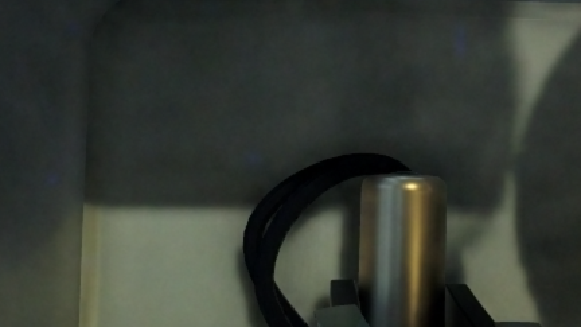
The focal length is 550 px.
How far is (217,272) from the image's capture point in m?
0.177

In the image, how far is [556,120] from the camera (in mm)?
185

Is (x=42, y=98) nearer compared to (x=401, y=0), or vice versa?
(x=42, y=98)

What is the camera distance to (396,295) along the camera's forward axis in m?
0.147

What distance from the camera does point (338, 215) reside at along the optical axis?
0.590ft

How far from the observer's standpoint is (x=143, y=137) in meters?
0.181

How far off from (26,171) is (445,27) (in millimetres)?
138

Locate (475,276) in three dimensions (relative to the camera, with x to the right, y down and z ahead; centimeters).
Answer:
(6.2, 3.8, 17.9)

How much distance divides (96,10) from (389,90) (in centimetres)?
9.8

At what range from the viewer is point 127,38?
7.22 inches

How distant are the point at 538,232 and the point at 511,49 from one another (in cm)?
6.3

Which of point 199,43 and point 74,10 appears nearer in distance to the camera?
point 74,10

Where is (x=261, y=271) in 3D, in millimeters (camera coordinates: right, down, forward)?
(-8, 31, 158)

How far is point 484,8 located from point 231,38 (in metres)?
0.087

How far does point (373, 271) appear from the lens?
15.1 cm

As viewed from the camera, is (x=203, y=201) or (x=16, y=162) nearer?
(x=16, y=162)

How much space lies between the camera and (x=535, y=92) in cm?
18.5
